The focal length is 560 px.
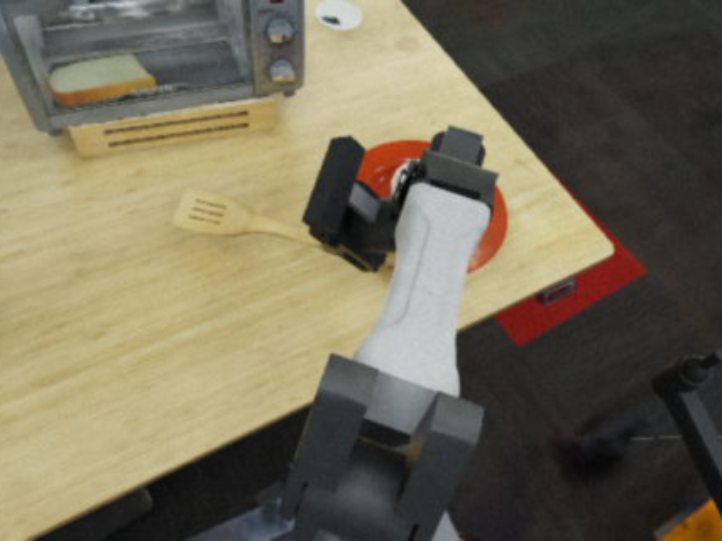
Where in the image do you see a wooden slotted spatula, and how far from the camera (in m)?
(234,225), 0.716 m

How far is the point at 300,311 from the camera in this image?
74.9 centimetres

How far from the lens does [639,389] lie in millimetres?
1694

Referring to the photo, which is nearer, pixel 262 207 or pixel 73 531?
pixel 262 207

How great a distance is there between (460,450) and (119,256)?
60.2 centimetres

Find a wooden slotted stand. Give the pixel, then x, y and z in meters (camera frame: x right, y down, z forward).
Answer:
[181,125], at (-0.271, -0.218, 0.834)

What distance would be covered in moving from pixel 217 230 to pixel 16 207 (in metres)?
0.303

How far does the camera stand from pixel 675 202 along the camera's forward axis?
6.955 ft

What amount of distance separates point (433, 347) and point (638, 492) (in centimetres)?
149.1

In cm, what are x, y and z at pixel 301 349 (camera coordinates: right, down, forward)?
(-7.7, 10.2, 72.3)

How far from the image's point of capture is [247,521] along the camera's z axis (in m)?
0.697

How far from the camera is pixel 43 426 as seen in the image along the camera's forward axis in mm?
627

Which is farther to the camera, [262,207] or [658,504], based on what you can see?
[658,504]

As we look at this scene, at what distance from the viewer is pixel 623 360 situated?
1.737m

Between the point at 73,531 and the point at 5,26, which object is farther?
the point at 73,531

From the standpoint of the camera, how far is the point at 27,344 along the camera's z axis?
672mm

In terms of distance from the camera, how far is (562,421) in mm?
1607

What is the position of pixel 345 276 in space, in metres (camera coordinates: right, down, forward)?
(-0.022, 0.008, 0.788)

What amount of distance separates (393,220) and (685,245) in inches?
72.33
